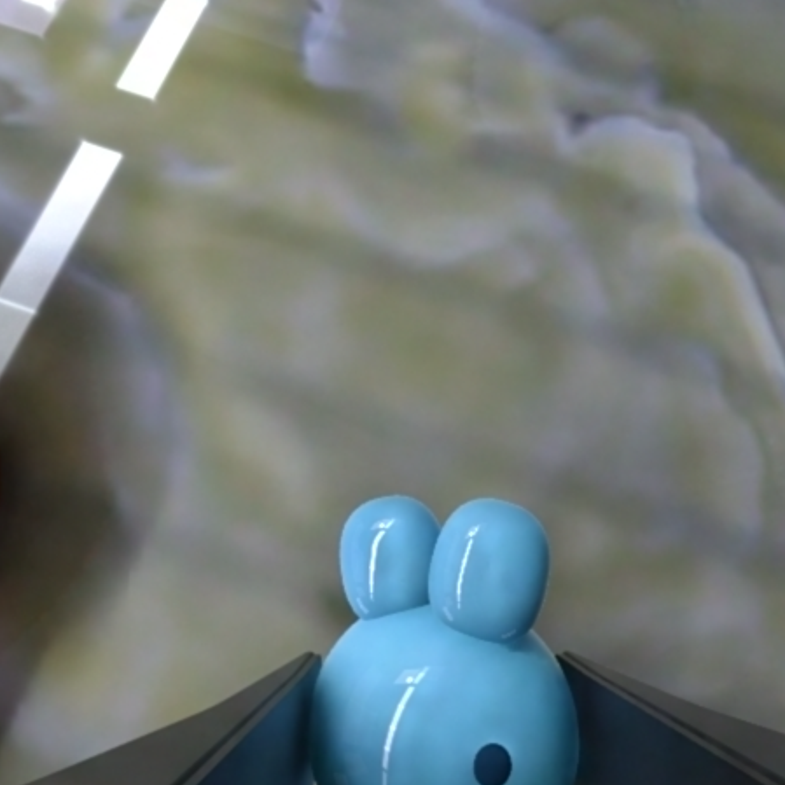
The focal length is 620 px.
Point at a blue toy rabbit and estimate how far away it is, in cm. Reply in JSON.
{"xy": [411, 710], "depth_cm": 7.8}
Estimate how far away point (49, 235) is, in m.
0.154
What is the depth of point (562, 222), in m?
0.160
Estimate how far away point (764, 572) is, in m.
0.138
